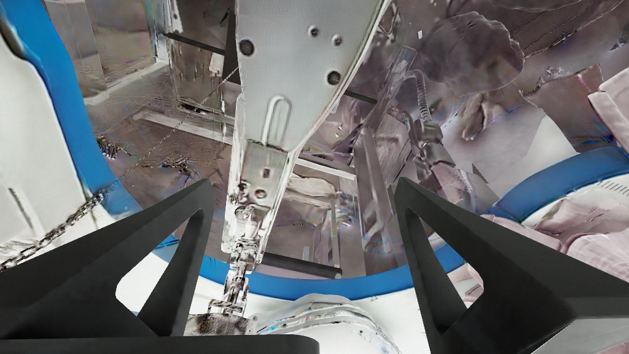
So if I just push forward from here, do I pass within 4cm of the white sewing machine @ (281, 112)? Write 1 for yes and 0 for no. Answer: 1
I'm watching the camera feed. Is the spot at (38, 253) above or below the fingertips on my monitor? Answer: below
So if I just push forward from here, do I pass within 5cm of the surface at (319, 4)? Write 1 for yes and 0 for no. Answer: 0
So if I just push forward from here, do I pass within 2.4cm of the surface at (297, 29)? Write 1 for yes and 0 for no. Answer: 0
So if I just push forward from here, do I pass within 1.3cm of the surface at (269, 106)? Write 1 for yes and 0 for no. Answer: 0
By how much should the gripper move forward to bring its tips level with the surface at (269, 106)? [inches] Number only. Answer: 2.4
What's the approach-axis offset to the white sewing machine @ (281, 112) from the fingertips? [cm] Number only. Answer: 6.0
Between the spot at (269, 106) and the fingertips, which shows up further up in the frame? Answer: the spot at (269, 106)
